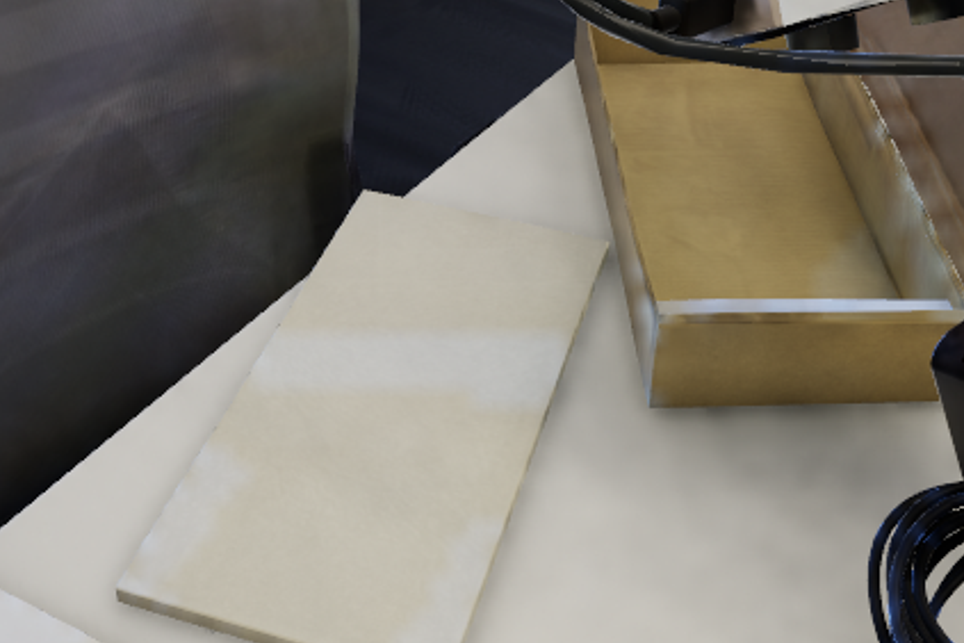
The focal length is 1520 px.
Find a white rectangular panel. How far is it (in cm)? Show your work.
Pixel: (331, 427)
Endpoints: (246, 378), (523, 480)
Span in pixels = sqrt((523 - 246)^2 + (480 - 378)^2) = 295 px
Actual span: about 11.7 cm
Distance = focal length * actual span / span in pixels = 1520 * 11.7 / 295 = 60.3 cm
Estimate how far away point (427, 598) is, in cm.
51.1
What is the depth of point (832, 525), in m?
0.552
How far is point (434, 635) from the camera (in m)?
0.499
